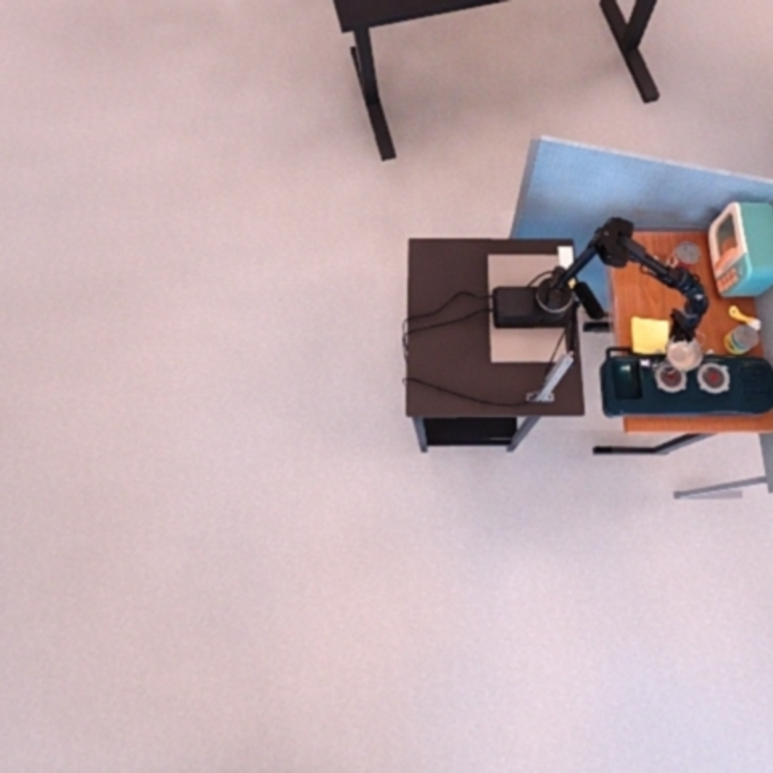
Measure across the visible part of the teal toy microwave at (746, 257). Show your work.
Real size: about 25.2 cm
Edges: (738, 203), (753, 296)
Size in pixels = sqrt((753 - 738)^2 + (296 - 203)^2) = 94 px
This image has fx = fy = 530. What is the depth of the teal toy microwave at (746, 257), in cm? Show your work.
Distance = focal length * real size / size in pixels = 530 * 25.2 / 94 = 142.1 cm
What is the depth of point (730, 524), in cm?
203.8
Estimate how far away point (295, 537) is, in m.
1.99
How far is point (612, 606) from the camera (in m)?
1.95
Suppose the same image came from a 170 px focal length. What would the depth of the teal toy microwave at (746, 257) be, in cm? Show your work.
Distance = focal length * real size / size in pixels = 170 * 25.2 / 94 = 45.6 cm
